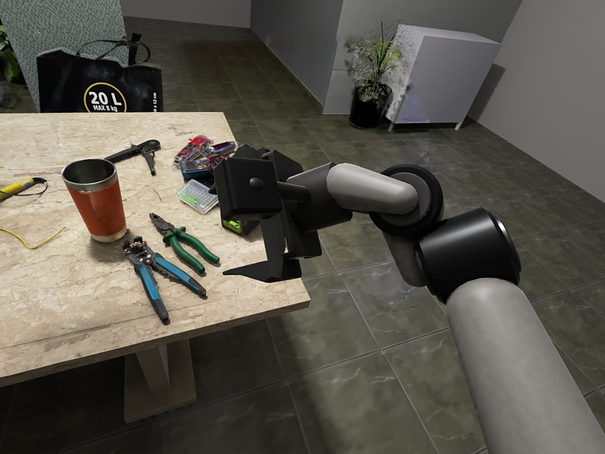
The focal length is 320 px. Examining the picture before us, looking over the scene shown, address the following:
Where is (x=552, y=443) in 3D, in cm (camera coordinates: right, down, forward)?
(12.7, 11.0, 16.3)

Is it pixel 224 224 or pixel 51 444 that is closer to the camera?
pixel 224 224

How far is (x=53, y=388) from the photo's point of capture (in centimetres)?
108.1

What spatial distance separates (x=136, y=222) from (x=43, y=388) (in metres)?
0.81

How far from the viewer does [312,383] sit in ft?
4.03

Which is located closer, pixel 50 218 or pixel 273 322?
pixel 50 218

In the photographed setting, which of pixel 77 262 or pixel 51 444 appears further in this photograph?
pixel 51 444

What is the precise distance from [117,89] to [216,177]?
1.39 m

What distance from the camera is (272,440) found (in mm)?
1070

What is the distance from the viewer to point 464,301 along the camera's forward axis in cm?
21.6

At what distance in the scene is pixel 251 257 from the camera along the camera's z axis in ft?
2.32

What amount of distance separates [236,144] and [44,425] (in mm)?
1074

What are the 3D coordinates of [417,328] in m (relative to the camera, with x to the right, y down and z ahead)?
(0.532, 0.473, 1.486)

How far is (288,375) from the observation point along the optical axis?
1.24m

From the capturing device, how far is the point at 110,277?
2.015ft

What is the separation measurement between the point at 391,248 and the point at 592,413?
0.15 meters

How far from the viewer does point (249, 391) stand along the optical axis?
1.17 meters
